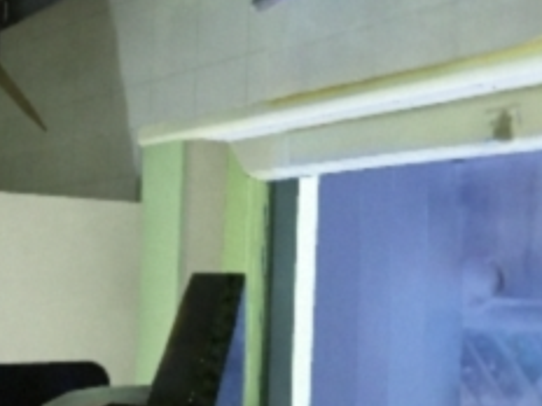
For pixel <176, 92> and pixel <410, 3>, which is farther from the camera?
=> pixel <176, 92>
Could you estimate how far pixel <143, 124> is from the camera (centimetres)? Don't use digits.
=> one hundred forty-five centimetres
How much farther off is pixel <45, 358> than pixel <349, 31> (centimetres)? Don't use digits.
=> twenty-six centimetres
Distance of pixel <190, 141> relative to pixel <410, 3> (centimetres)? Don't use digits.
=> forty-one centimetres
